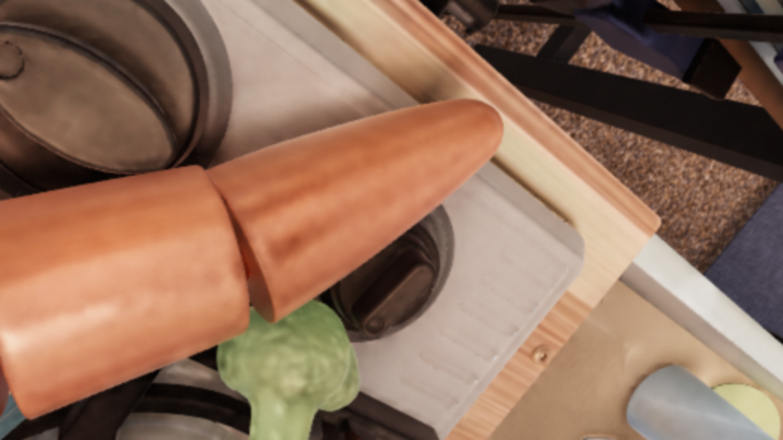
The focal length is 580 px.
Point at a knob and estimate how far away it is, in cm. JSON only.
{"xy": [33, 65], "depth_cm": 9.6}
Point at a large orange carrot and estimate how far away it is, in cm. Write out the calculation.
Location: (129, 287)
Opposite edges: (98, 181), (135, 378)
Apparent size = sqrt((135 - 98)**2 + (378 - 181)**2) = 200 px
Actual size ~ 3.4 cm
Depth = focal length * actual size / apparent size = 580 * 3.4 / 200 = 9.9 cm
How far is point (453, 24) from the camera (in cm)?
70.9
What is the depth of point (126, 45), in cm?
10.8
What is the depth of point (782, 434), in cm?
38.7
